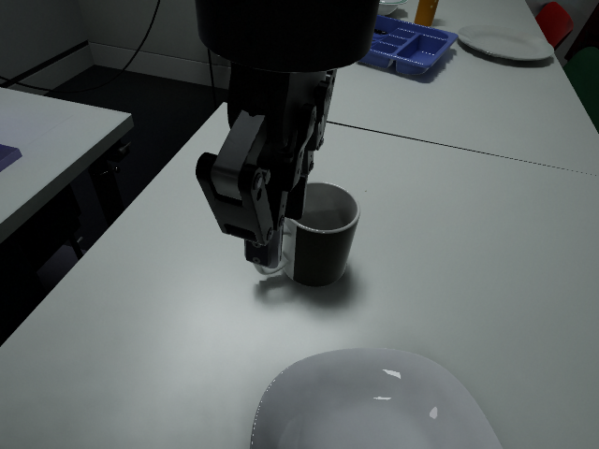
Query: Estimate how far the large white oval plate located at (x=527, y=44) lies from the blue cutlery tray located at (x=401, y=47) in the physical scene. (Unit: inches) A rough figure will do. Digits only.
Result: 19
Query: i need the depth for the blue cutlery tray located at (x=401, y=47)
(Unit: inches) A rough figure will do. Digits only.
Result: 39
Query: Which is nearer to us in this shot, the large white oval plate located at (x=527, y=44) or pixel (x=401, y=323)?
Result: pixel (x=401, y=323)
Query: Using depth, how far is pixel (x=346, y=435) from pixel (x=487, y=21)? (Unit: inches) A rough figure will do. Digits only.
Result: 57
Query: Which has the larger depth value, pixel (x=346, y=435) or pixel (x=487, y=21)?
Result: pixel (x=487, y=21)
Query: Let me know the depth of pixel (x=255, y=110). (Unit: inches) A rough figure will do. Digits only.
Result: 6
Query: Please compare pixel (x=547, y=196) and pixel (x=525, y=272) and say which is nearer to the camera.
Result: pixel (x=525, y=272)
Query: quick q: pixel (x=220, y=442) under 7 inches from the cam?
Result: No
